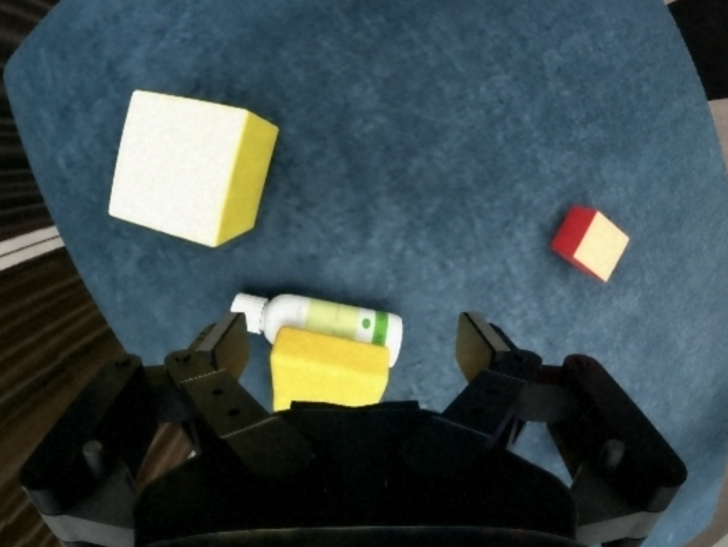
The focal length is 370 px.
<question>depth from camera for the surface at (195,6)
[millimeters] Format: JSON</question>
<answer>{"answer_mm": 207}</answer>
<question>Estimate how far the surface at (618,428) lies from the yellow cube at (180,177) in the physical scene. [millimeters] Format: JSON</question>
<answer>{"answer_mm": 203}</answer>
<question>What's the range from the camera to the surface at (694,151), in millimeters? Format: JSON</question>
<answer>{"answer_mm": 234}</answer>
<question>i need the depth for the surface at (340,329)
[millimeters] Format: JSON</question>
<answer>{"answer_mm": 232}</answer>
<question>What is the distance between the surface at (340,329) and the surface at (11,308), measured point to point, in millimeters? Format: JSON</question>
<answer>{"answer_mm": 573}</answer>
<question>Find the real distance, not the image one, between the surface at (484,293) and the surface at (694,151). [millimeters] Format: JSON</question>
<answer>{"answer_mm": 249}</answer>
